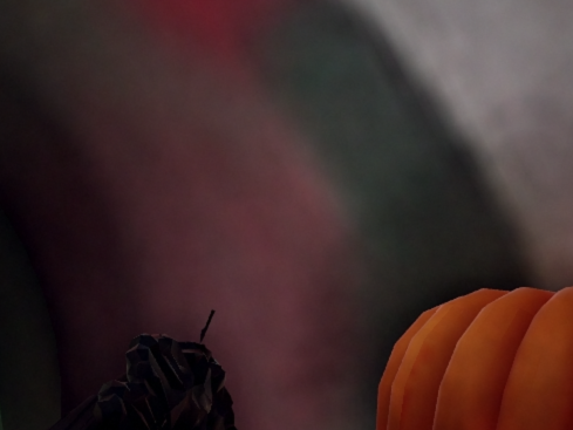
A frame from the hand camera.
From the fingertips, how far forward (along the gripper axis) is the surface at [0, 256]? Reply in plain English.

In the pointing direction, the distance still to close between the jaws and the surface at [0, 256] is 0.011 m.

What is the fingertip distance to the surface at [39, 289]? Reply in plain English.

Measured from the fingertips, the surface at [39, 289] is 0.043 m away.

I'm aiming for the surface at [0, 256]: left or right from here? Reply in plain English.

The lateral correction needed for the surface at [0, 256] is to the left.

